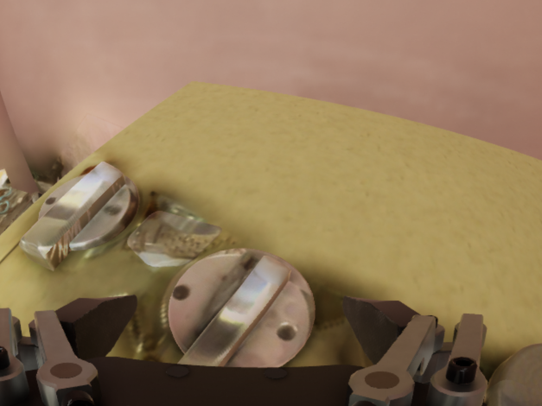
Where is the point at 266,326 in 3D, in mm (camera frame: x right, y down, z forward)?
(-2, 63, 161)

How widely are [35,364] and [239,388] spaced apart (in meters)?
0.066

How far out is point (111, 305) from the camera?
11.3 cm

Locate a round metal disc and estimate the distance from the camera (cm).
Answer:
(237,326), 14.6 cm

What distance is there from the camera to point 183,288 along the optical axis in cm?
17.5

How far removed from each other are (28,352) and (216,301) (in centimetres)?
10.8

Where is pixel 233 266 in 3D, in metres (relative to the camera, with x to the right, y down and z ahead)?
(-0.021, 0.037, 0.189)

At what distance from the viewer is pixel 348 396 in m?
0.046

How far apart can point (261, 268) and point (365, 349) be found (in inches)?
2.90

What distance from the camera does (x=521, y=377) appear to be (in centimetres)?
11.9

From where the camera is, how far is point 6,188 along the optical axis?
2.715 feet

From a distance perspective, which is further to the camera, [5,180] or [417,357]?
[5,180]

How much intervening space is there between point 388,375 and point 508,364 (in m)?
0.145

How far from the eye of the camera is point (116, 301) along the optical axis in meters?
0.117

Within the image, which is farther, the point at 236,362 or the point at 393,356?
the point at 236,362

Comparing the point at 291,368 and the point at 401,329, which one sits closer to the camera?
the point at 291,368

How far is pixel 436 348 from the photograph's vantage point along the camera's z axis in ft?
0.253

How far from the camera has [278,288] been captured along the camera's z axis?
17.0 centimetres
